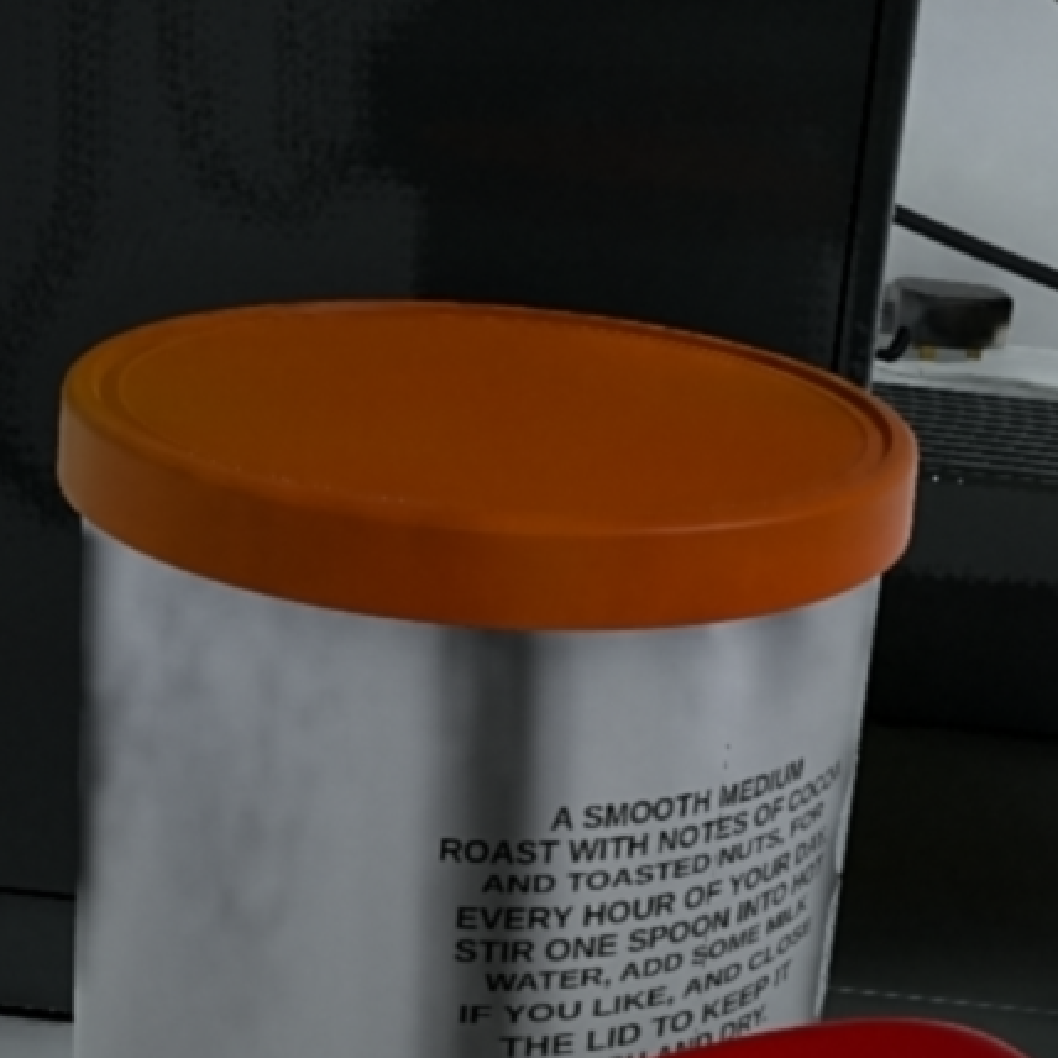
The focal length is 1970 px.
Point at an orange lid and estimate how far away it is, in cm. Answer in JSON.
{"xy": [391, 498], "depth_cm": 14.8}
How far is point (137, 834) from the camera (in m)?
0.162
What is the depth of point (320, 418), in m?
0.167
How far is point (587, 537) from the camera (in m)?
0.144
